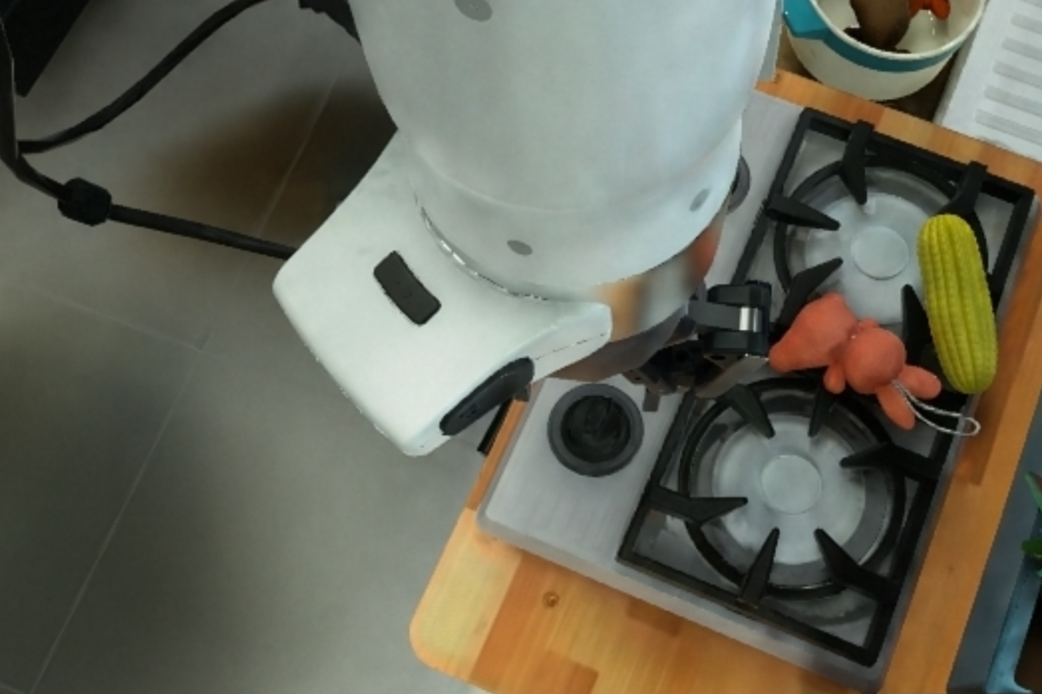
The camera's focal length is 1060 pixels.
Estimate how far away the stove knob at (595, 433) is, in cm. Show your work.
True span ≈ 3.6 cm
Opposite edges: (595, 393), (595, 463)
Apparent span = 463 − 393 = 70 px
Depth = focal length × true span ÷ apparent span = 1060 × 3.6 ÷ 70 = 54.5 cm
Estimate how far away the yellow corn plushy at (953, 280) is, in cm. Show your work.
True span ≈ 9.2 cm
Opposite edges: (941, 214), (975, 393)
Apparent span = √((975 − 941)² + (393 − 214)²) = 182 px
Depth = focal length × true span ÷ apparent span = 1060 × 9.2 ÷ 182 = 53.6 cm
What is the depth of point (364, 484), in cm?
115.0
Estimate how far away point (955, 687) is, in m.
0.47
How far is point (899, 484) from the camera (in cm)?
54.0
